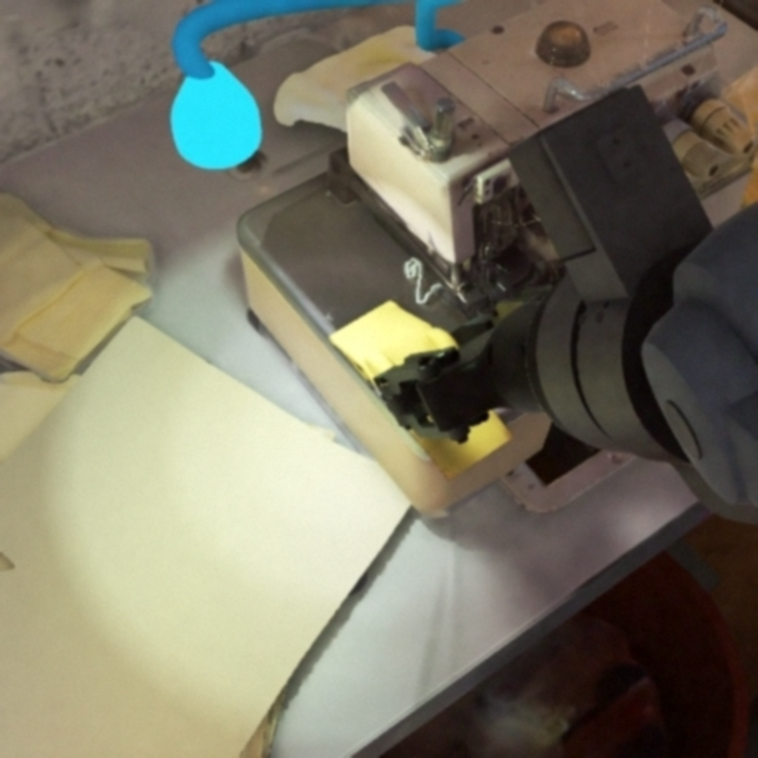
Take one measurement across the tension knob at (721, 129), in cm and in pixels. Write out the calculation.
True size ≈ 4.1 cm
Edges: (696, 103), (747, 155)
Apparent size = √((747 - 696)² + (155 - 103)²) = 73 px
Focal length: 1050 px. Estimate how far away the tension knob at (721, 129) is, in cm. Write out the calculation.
Distance from the camera = focal length × true size / apparent size = 1050 × 4.1 / 73 = 59.0 cm
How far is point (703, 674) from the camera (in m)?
0.958
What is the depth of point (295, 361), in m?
0.701
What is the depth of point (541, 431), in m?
0.628
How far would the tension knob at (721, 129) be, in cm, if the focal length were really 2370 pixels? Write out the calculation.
Distance from the camera = focal length × true size / apparent size = 2370 × 4.1 / 73 = 133.1 cm
